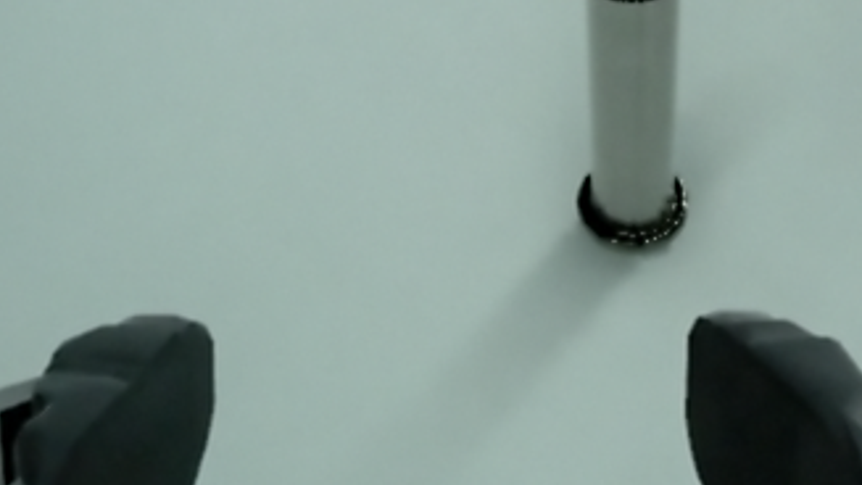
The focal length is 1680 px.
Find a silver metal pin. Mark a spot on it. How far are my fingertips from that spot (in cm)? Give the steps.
Where the fingertips would meet: pixel (453, 415), depth: about 12.2 cm
Silver metal pin: pixel (610, 196), depth: about 23.6 cm
Forward = object depth - fingertip depth = 23.6 - 12.2 = 11.4 cm
Right of the fingertips: about 1.9 cm
Down from the fingertips: about -0.5 cm
Straight-line distance = sqrt(forward^2 + right^2 + down^2) = sqrt(11.4^2 + 1.9^2 + (-0.5)^2) = 11.6 cm
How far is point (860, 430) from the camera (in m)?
0.09
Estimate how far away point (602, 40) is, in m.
0.21
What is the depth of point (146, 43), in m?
0.27
